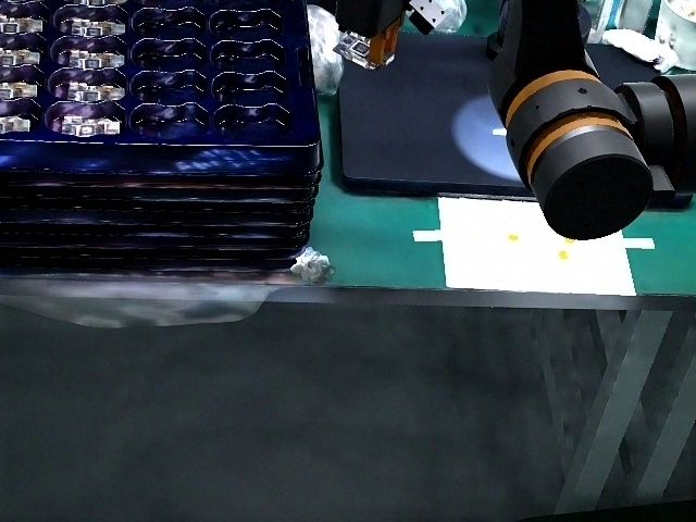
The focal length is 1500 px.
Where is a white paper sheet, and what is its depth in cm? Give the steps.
Location: (532, 261)
Edge pixels: (442, 239), (625, 248)
Size in the image = √((625 − 442)² + (248 − 239)²) = 183 px
Physical size ≈ 20.2 cm
Depth = focal length × physical size ÷ size in the image = 1500 × 20.2 ÷ 183 = 165.6 cm
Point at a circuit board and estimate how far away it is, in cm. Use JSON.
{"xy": [359, 51], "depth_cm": 148.3}
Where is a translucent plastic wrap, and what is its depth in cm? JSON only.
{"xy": [235, 301], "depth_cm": 153.2}
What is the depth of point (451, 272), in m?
1.587
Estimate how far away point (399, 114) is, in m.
1.730
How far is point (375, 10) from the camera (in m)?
1.358
